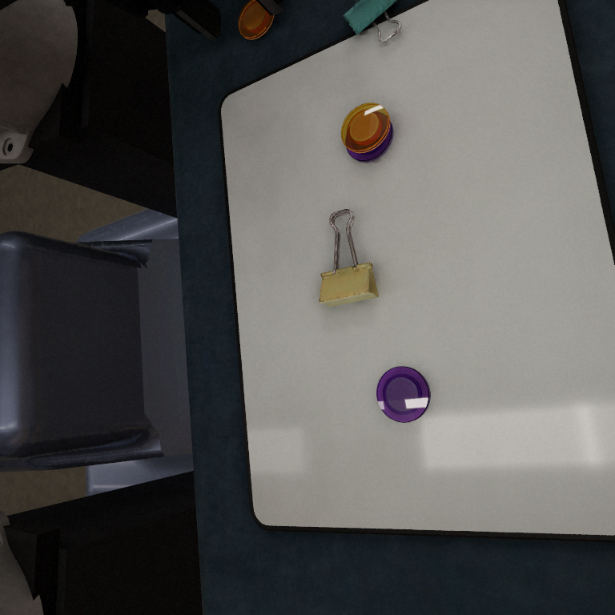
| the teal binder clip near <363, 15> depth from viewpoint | 13 in |
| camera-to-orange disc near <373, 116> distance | 12 in |
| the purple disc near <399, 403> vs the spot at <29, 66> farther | The spot at <29, 66> |
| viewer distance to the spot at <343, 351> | 12 in |
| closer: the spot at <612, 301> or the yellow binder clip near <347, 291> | The spot at <612, 301> |
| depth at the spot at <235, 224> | 14 in |
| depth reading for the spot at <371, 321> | 12 in |
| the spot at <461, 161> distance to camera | 11 in |
